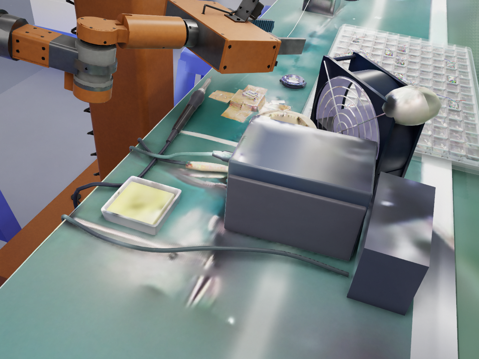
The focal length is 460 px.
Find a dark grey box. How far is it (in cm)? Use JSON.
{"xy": [406, 248], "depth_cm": 45.0}
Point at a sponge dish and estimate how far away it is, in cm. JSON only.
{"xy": [119, 218], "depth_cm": 54.4}
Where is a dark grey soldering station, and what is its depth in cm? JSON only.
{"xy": [274, 183], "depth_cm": 49.9}
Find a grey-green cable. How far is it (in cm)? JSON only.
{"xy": [196, 153], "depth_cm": 62.0}
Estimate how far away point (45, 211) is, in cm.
126.2
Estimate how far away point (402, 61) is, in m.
0.94
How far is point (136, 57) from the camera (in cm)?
85.6
